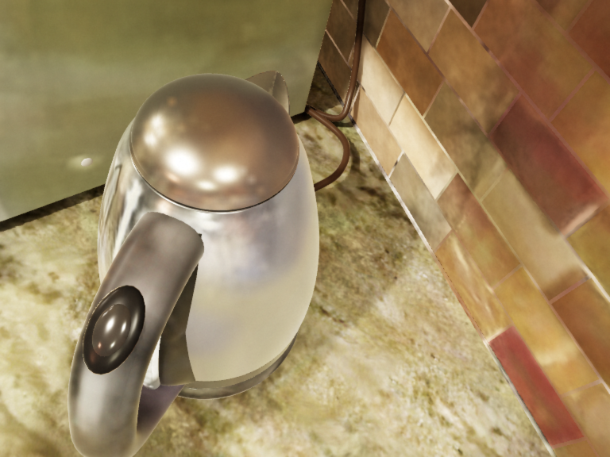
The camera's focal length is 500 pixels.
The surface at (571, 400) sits 0.388 m from the camera.
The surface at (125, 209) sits 0.236 m from the camera.
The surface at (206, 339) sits 0.288 m from the camera.
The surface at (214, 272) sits 0.243 m from the camera.
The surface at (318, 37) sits 0.468 m from the camera.
